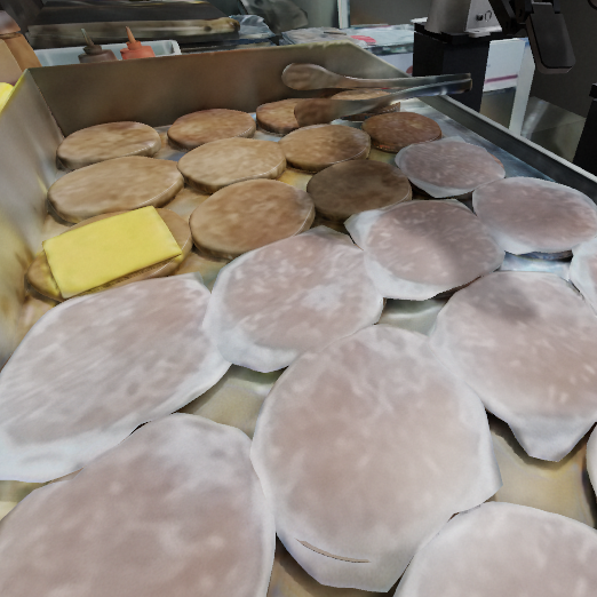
Estimate the camera's range to pixel (318,533). -> 179 mm
is pixel (379,557) more distant from the lens than pixel (411,423)
Yes or no? -> no
What is the distance between the camera and pixel (56,512)? -> 211 mm
How far off is pixel (98,581) from whoever took this picture? -> 190 mm
